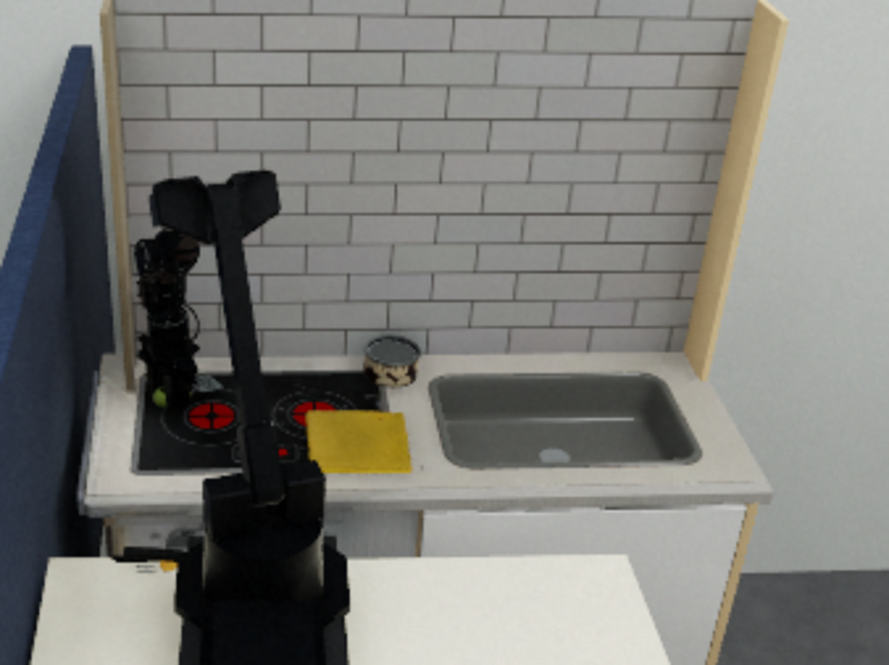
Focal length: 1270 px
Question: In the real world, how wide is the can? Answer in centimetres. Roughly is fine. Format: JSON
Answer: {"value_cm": 6}

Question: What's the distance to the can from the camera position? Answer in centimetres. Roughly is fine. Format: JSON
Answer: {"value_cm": 148}

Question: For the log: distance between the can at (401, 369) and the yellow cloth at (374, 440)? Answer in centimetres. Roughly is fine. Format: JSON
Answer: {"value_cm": 12}

